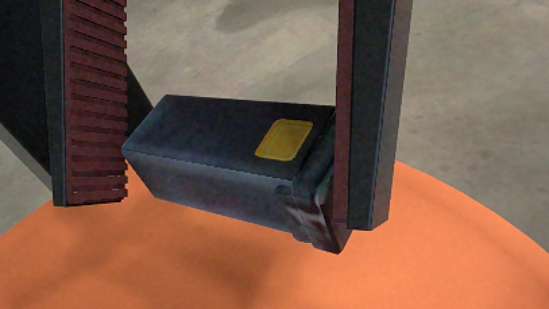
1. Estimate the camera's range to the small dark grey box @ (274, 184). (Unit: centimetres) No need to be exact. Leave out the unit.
10
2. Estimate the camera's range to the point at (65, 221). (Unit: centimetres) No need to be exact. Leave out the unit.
21
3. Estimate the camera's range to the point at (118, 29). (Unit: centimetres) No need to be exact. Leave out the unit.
13
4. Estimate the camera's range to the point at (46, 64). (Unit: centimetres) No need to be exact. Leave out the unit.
12
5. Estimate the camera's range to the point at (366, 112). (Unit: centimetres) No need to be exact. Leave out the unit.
9
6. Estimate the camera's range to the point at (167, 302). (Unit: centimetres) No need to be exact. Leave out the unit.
15
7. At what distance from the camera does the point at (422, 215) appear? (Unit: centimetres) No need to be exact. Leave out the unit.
16
